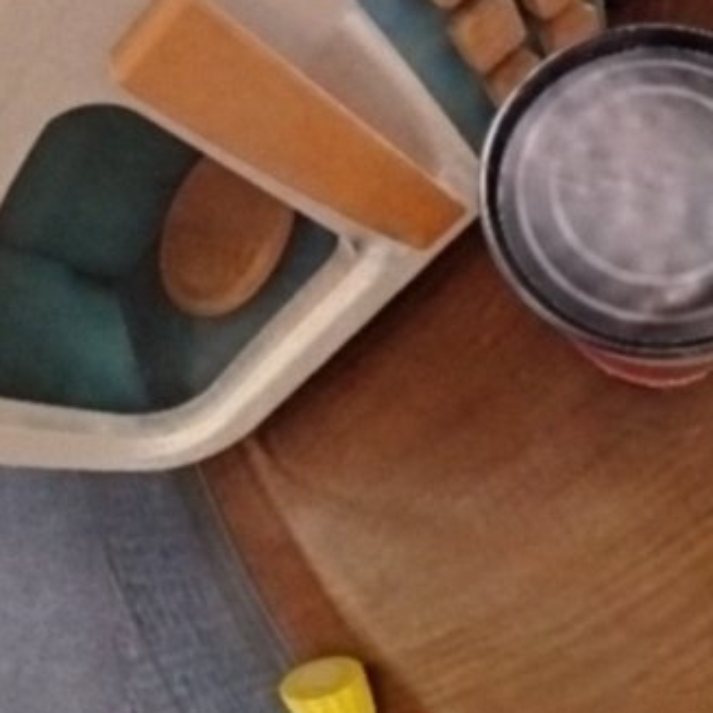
The image puts the spot at column 406, row 454 at a depth of 16.7 cm.
Measured from the camera, the spot at column 304, row 674 is 16.1 cm away.
The depth of the spot at column 397, row 376 is 17.2 cm.
The spot at column 321, row 685 sits 15.0 cm from the camera.
Between the spot at column 336, row 509 and the spot at column 506, row 349, the object deeper in the scene is the spot at column 336, row 509.
In the real scene, the spot at column 321, row 685 and the spot at column 341, row 267 are separated by 13.9 cm, point to point.
